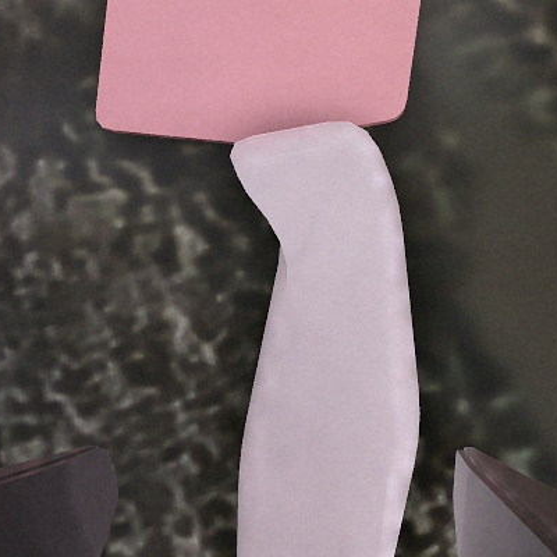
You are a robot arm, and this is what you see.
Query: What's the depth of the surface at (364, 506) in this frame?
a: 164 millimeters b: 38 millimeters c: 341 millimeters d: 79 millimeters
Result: a
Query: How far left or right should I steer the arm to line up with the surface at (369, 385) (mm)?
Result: Right by 13 millimeters
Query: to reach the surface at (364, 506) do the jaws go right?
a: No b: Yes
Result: b
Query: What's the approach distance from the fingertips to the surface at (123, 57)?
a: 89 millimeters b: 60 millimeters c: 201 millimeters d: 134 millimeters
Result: a
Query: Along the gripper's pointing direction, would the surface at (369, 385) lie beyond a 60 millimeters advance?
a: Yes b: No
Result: b
